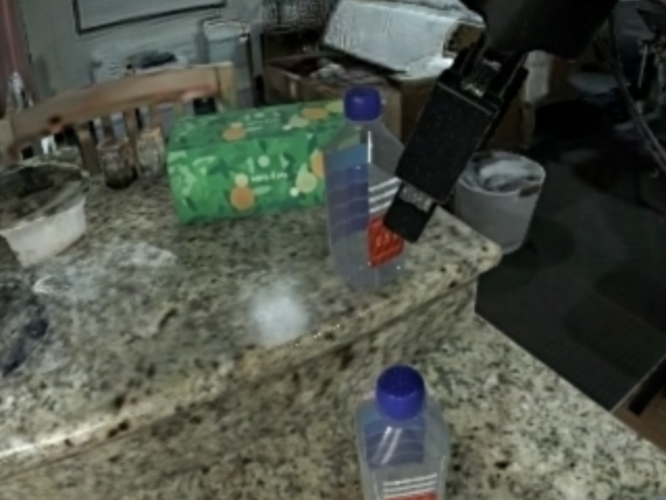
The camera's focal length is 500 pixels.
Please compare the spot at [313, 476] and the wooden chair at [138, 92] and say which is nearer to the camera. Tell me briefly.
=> The spot at [313, 476], I think.
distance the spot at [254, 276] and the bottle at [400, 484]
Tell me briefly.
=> Roughly 25.7 centimeters.
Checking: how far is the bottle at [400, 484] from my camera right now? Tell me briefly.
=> Depth: 31.3 centimeters.
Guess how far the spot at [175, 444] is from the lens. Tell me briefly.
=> About 41.7 centimeters.
